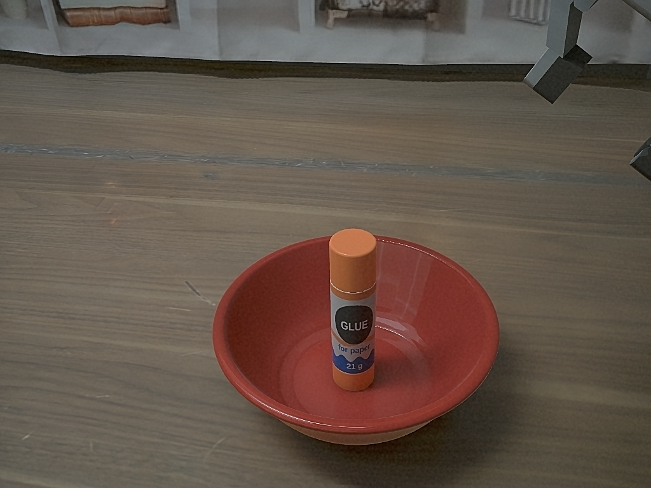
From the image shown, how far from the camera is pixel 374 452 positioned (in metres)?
0.358

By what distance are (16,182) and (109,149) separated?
9.5 cm

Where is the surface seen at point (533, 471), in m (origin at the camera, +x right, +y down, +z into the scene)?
(0.111, 0.122, 0.345)

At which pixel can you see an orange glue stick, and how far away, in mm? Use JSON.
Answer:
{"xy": [349, 318], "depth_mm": 356}

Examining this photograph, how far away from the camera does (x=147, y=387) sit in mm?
401

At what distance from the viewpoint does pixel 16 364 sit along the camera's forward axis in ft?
1.382

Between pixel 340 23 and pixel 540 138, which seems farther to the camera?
pixel 340 23

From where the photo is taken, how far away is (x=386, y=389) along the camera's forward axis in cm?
39.3

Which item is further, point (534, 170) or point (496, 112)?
point (496, 112)

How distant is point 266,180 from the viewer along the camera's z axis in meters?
0.604

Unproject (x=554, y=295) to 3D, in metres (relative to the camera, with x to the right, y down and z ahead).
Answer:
(0.163, 0.036, 0.460)

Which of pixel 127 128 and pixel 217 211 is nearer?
pixel 217 211

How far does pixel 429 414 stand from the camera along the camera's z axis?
310 mm

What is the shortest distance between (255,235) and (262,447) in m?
0.209

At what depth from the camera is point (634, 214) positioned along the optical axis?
21.24 inches

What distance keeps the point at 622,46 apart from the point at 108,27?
23.80 inches

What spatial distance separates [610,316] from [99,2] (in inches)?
26.62

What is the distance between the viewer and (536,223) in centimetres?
53.3
